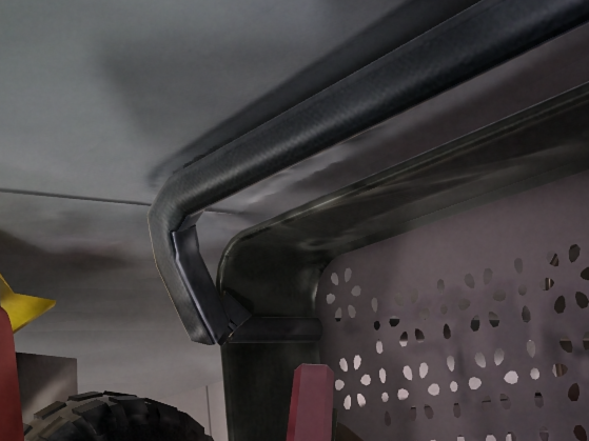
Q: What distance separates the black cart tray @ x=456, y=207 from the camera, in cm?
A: approximately 46.6cm
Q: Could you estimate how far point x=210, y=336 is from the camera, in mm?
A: approximately 498mm
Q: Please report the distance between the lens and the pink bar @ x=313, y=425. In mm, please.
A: approximately 174mm
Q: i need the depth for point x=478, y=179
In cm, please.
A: approximately 42.6cm
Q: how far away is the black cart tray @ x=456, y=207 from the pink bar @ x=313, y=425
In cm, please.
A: approximately 30.4cm
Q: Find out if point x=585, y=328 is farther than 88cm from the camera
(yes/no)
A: no
